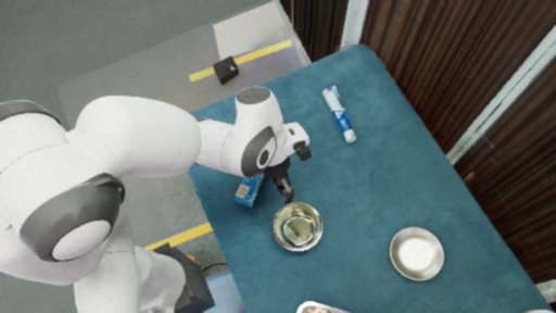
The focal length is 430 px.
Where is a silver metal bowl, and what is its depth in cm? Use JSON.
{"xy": [293, 235], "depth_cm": 114.0}
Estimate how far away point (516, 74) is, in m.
1.024
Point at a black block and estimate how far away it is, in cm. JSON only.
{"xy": [228, 65], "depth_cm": 217.2}
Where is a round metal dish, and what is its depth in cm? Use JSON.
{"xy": [420, 255], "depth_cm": 110.7}
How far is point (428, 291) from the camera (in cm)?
107.3
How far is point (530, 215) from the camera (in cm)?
110.8
